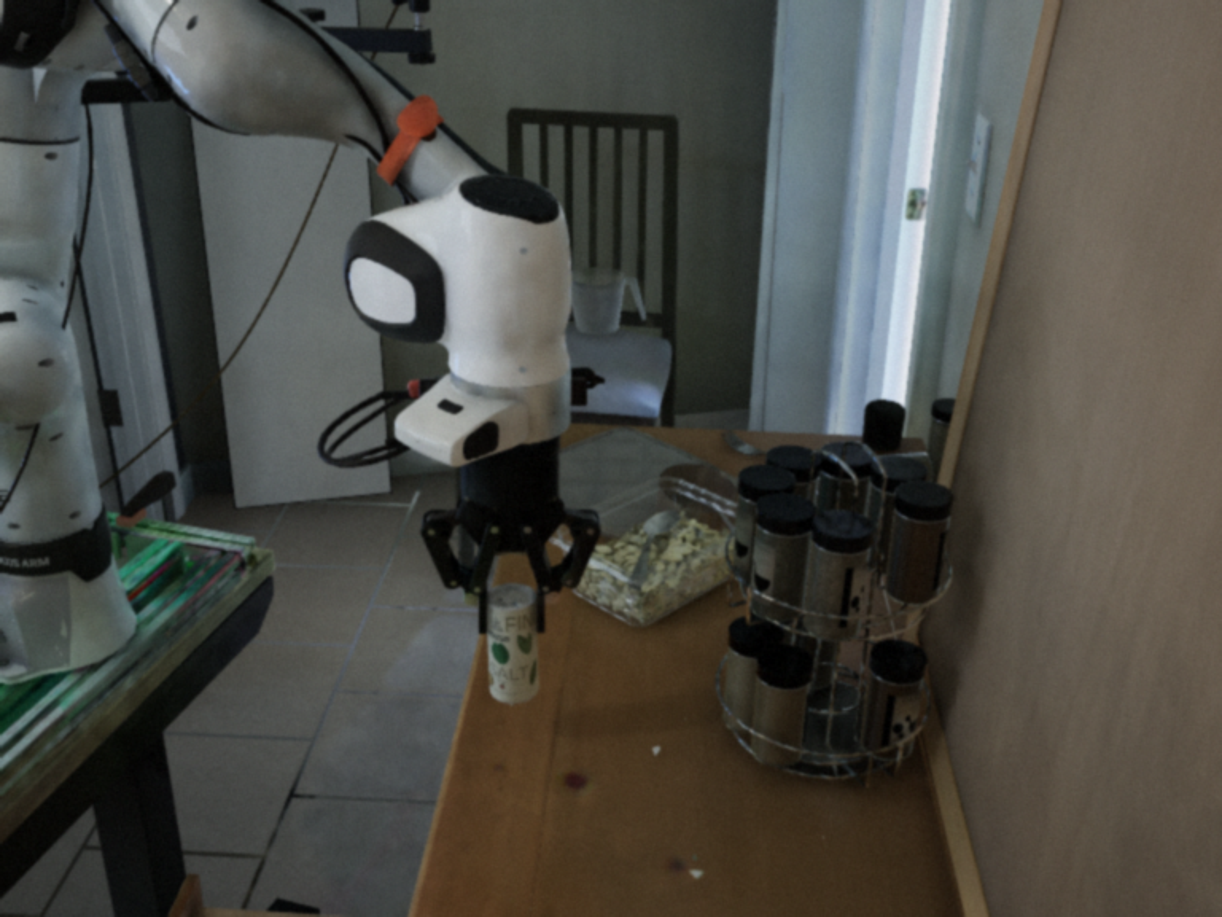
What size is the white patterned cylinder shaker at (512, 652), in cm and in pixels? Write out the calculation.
Real size ≈ 9.8 cm
Edges: (510, 582), (514, 703)
Apparent size = sqrt((514 - 510)^2 + (703 - 582)^2) = 121 px
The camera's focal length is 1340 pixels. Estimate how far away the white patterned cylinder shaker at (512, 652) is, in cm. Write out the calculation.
Distance = focal length * real size / apparent size = 1340 * 9.8 / 121 = 108.5 cm
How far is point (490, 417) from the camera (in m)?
0.934
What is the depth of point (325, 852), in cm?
223.6
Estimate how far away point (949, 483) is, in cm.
114.1
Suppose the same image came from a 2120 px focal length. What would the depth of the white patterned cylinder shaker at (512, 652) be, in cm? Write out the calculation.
Distance = focal length * real size / apparent size = 2120 * 9.8 / 121 = 171.7 cm
